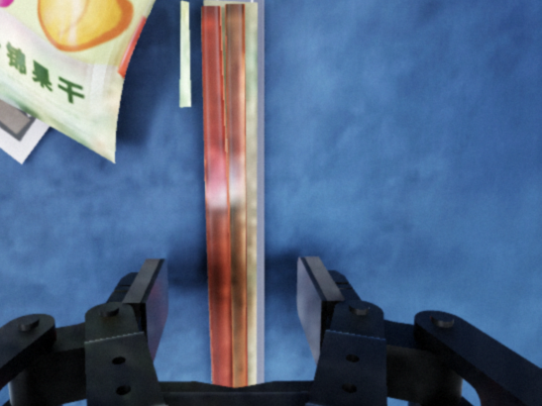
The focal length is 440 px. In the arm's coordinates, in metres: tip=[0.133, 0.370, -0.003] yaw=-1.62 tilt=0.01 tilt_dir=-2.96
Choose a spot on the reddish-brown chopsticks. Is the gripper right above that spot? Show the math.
Reddish-brown chopsticks: at (226, 104)
Going straight down, the gripper lands at: (232, 279)
Gap right in the image ≈ -0.001 m
Gap up in the image ≈ 0.063 m
Image right, in the arm's axes = (cos(yaw), sin(yaw)) = (cos(-1.62), sin(-1.62)) = (-0.049, -0.999)
Image up, in the arm's axes = (-sin(yaw), cos(yaw)) = (0.999, -0.049)
Move = gap right × image right + gap up × image up = -0.001 × (-0.049, -0.999) + 0.063 × (0.999, -0.049) = (0.063, -0.002) m
Goal = tip + move = (0.133, 0.370) + (0.063, -0.002) = (0.196, 0.368) m
Length of the move = √(0.063² + (-0.002)²) = 0.063 m
Lined up (within 0.02 m)? 0.063 ≥ 0.02, so no
